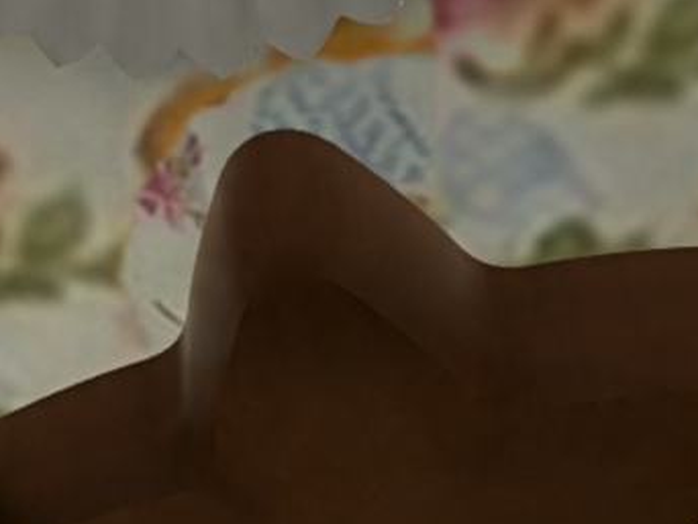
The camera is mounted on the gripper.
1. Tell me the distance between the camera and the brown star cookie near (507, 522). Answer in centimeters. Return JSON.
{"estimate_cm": 10.4}
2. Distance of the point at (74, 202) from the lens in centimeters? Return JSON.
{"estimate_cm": 16.9}
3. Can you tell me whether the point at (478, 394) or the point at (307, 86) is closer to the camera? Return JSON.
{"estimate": "point at (478, 394)"}
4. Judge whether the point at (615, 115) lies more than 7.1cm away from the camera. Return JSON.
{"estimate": true}
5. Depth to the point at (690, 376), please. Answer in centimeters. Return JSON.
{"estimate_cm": 10.1}
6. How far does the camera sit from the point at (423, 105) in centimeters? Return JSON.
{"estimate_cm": 16.4}
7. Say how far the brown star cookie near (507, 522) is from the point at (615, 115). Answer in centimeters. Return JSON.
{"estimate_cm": 7.0}
